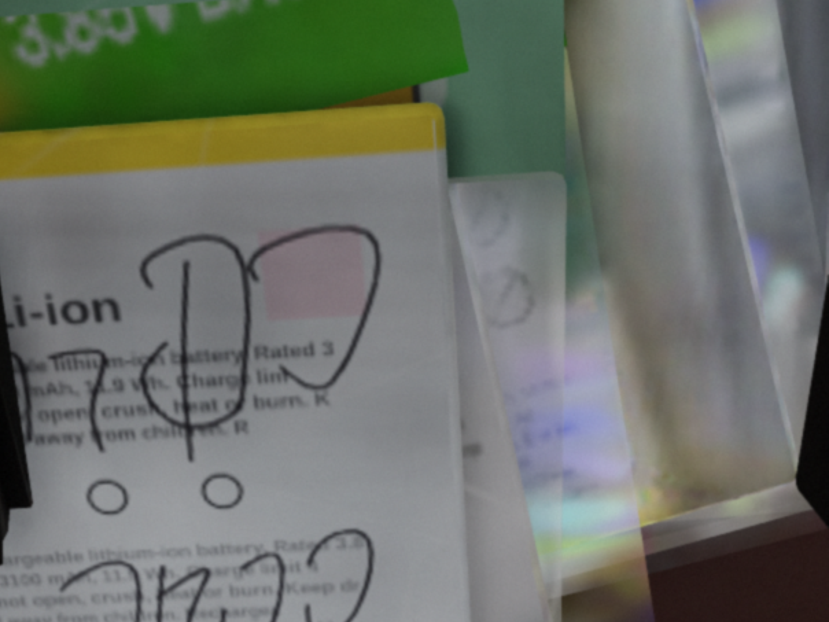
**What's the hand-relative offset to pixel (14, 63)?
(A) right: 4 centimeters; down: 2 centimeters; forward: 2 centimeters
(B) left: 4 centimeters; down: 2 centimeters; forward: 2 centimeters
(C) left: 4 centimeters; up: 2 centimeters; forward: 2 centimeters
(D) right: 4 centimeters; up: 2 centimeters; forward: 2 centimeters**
C

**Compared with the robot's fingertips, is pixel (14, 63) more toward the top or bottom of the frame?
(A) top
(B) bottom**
A

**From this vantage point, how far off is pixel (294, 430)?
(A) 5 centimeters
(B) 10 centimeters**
B

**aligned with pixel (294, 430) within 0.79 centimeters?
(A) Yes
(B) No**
B

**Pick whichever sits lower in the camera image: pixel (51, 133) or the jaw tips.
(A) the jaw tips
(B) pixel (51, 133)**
A

